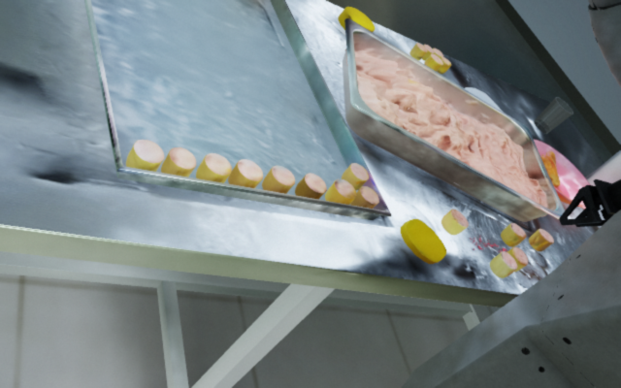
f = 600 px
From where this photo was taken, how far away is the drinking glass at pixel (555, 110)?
164 cm
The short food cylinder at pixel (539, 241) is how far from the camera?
117 cm
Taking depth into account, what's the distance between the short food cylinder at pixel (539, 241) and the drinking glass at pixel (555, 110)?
61 cm
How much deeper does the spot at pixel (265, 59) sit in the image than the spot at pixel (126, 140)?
33 cm
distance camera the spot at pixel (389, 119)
107 cm
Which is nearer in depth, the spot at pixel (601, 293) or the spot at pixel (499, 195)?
the spot at pixel (601, 293)
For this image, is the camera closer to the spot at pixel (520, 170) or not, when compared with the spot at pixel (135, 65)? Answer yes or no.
no
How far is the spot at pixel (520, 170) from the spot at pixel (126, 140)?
88 cm
